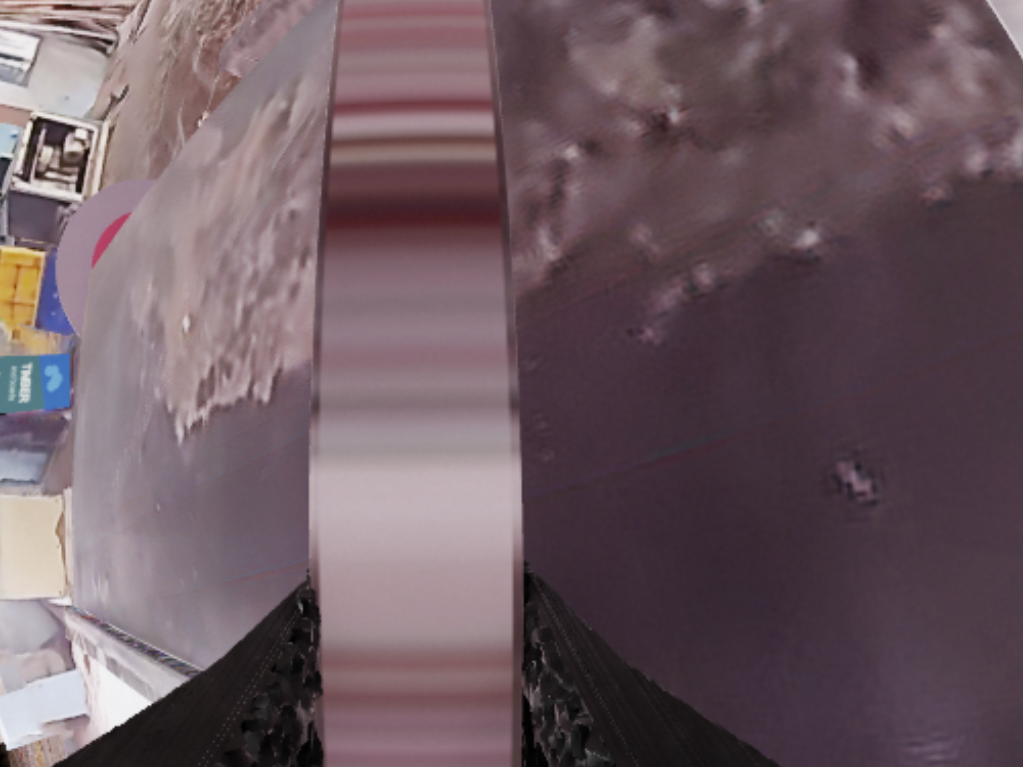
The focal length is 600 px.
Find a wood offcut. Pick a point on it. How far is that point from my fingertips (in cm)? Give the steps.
Where the fingertips would meet: at (424, 597), depth ≈ 9.9 cm
Wood offcut: at (402, 765), depth ≈ 7.7 cm
Forward = object depth − fingertip depth = 7.7 − 9.9 = -2.2 cm
Right of the fingertips ≈ -0.3 cm
Down from the fingertips ≈ 2.0 cm
Straight-line distance = √(forward² + right² + down²) = √((-2.2)² + (-0.3)² + 2.0²) = 3.0 cm
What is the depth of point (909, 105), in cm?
6.8
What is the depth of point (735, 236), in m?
0.094
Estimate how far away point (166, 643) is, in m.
0.259
